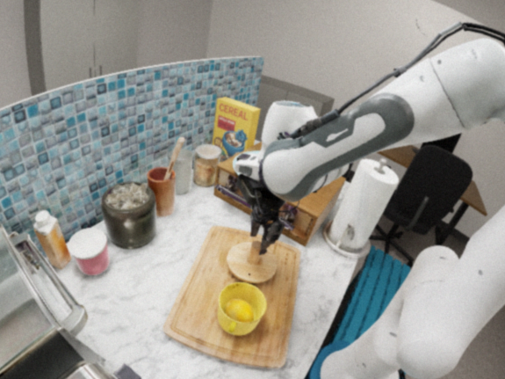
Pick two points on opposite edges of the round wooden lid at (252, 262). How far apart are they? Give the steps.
Actual size ≈ 14.4 cm
Edges: (226, 262), (276, 262)
Size in pixels = 276 − 226 = 50 px
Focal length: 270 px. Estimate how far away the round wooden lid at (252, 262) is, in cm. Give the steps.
Depth = focal length × actual size ÷ size in pixels = 270 × 14.4 ÷ 50 = 77.8 cm
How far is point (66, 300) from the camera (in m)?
0.42
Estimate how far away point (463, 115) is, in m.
0.23
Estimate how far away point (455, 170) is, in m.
1.33
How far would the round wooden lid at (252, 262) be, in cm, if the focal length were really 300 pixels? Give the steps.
Depth = focal length × actual size ÷ size in pixels = 300 × 14.4 ÷ 50 = 86.4 cm
